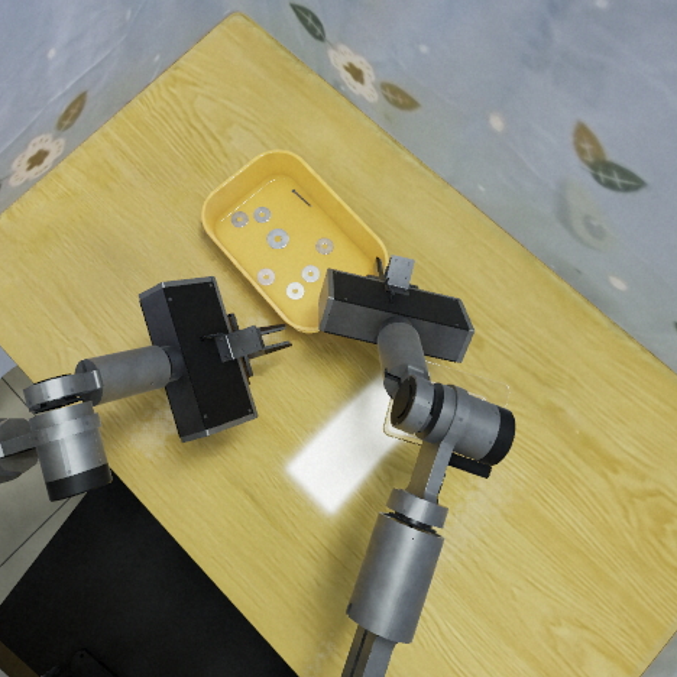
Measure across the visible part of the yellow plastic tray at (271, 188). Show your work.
Physical size: about 16.4 cm
Edges: (246, 277), (338, 196)
Size in pixels = sqrt((338 - 246)^2 + (277 - 196)^2) = 123 px
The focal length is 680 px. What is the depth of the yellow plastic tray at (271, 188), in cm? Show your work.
Depth = focal length * physical size / size in pixels = 680 * 16.4 / 123 = 90.7 cm
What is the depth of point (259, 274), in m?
0.935
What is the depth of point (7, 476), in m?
0.637
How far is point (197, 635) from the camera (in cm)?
120.3
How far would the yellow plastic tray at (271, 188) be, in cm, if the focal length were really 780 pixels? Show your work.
Depth = focal length * physical size / size in pixels = 780 * 16.4 / 123 = 104.0 cm
